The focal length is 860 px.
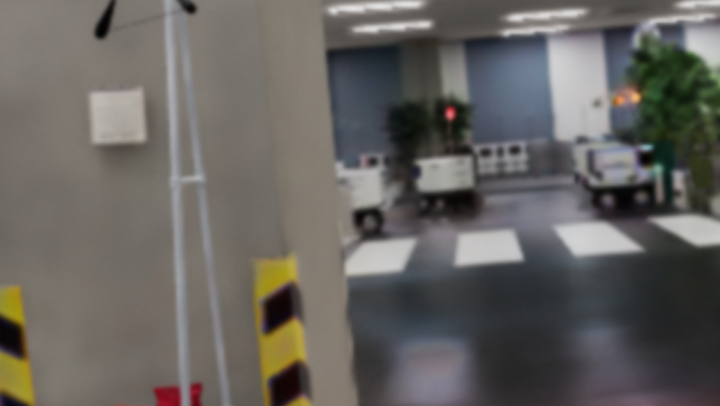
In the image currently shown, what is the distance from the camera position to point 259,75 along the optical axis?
6.692 feet

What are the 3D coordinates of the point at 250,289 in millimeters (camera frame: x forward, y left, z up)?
(2091, 246, -198)

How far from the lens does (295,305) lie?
2102 mm

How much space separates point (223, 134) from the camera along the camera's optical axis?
206.5 cm

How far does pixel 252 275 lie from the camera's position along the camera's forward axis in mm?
2070

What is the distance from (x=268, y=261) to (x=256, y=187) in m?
0.17

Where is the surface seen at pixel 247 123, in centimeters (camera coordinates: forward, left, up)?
(205.4, 25.0, 18.6)

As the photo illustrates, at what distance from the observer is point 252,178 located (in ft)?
6.78

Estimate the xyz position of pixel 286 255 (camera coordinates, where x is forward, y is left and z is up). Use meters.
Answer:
(2.092, 0.164, -0.120)

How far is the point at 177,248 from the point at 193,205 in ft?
1.08

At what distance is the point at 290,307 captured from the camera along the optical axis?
2066 millimetres

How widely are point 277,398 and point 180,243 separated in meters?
0.52

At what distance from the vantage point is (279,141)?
2113 millimetres

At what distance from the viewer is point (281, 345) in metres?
2.08

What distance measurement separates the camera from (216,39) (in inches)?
80.57
